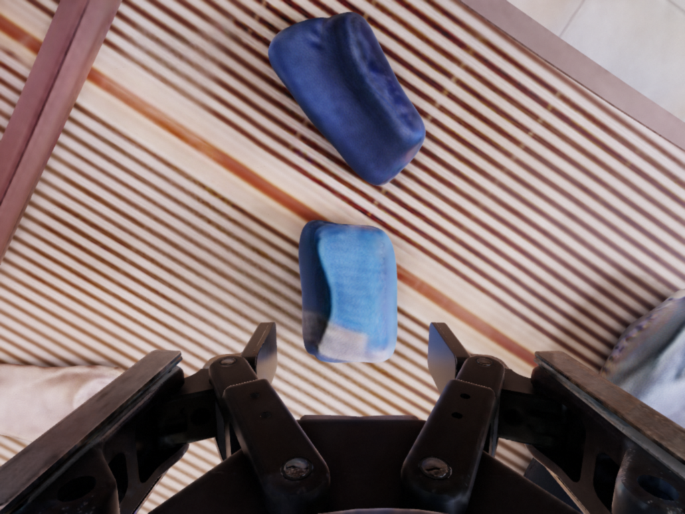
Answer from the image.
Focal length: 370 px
width of the bright blue rolled socks at (364, 317)? Report lengths in cm. Answer in a sentence.
Width-wise, the bright blue rolled socks at (364, 317) comes in at 5.2 centimeters.

2 centimeters wide hole, the navy blue rolled socks at (354, 119) pass or not
no

What is the maximum extent of the navy blue rolled socks at (354, 119)? Report lengths in cm. Answer in a sentence.
The estimate for the length of the navy blue rolled socks at (354, 119) is 8.4 centimeters.

Estimate, in the real 3D scene, the distance from the bright blue rolled socks at (364, 317) to the navy blue rolled socks at (354, 119). Report lengths in cm. Answer in a sentence.
The Euclidean distance from the bright blue rolled socks at (364, 317) to the navy blue rolled socks at (354, 119) measures 9.9 centimeters.

